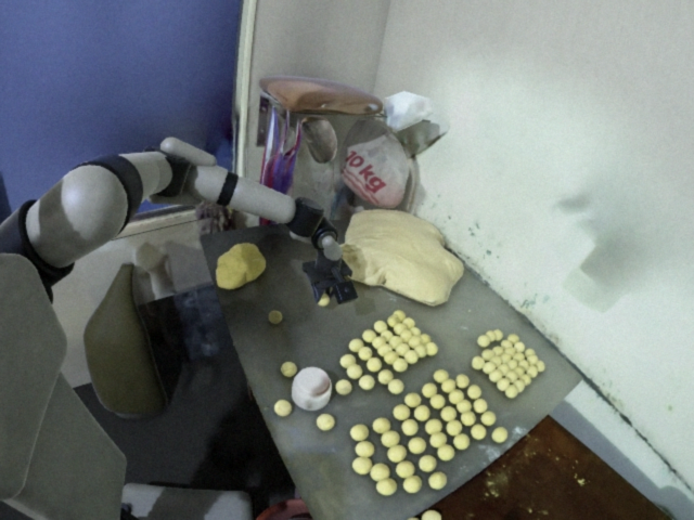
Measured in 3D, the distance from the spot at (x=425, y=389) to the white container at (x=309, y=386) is 0.25 metres.
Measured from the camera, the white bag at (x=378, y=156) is 1.18 metres away.
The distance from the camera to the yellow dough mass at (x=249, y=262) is 0.91 metres.
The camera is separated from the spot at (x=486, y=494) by 0.51 metres.
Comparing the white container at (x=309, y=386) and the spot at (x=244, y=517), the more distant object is the spot at (x=244, y=517).
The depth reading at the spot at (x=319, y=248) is 0.70 metres.
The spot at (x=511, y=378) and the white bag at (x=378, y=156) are 0.84 metres apart.
